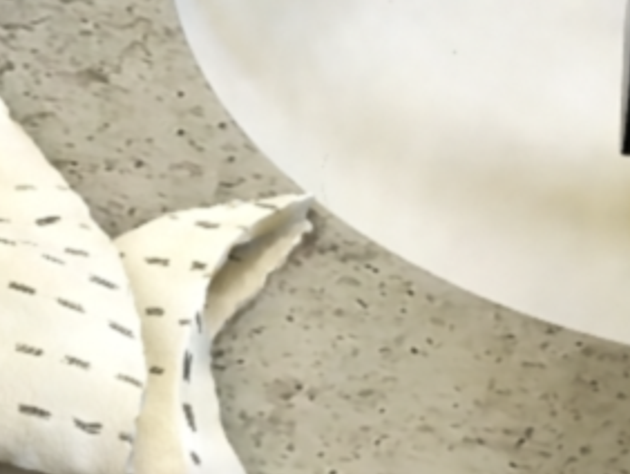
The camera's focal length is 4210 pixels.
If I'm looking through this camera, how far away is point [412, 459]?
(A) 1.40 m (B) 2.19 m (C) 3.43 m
A
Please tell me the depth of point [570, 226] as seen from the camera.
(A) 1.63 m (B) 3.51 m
A
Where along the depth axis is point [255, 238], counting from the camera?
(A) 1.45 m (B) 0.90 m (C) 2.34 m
A
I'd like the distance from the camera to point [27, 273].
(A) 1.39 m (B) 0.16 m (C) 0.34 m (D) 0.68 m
A
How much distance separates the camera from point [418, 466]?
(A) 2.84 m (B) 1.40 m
B
